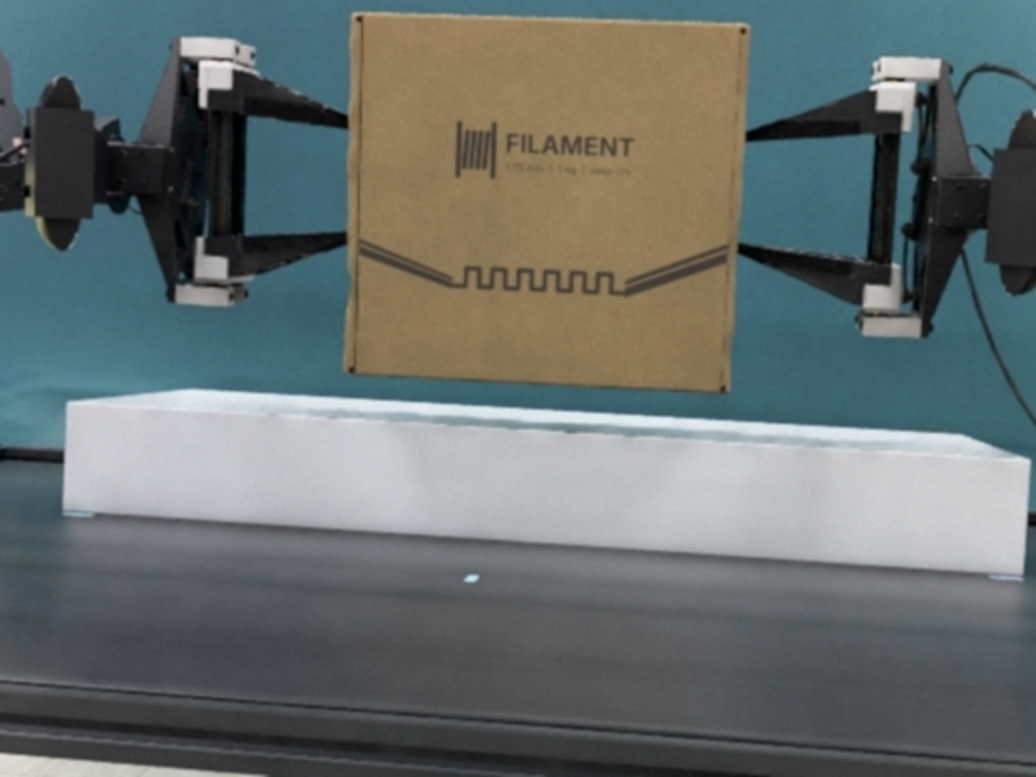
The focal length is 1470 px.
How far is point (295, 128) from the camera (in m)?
1.14
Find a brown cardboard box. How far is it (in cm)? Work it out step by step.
Pixel: (502, 258)
Edges: (349, 195), (740, 209)
Size in pixels = sqrt((740 - 349)^2 + (209 - 195)^2) = 391 px
Physical size: about 21.4 cm
Distance from the camera = focal length * physical size / size in pixels = 1470 * 21.4 / 391 = 80.5 cm
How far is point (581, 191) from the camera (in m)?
0.80
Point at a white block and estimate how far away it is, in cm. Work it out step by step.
Pixel: (786, 473)
Edges: (66, 443), (1026, 508)
Size in pixels = sqrt((1026 - 66)^2 + (508 - 443)^2) = 962 px
Physical size: about 55.8 cm
Distance from the camera = focal length * physical size / size in pixels = 1470 * 55.8 / 962 = 85.3 cm
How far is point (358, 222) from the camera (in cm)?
81.1
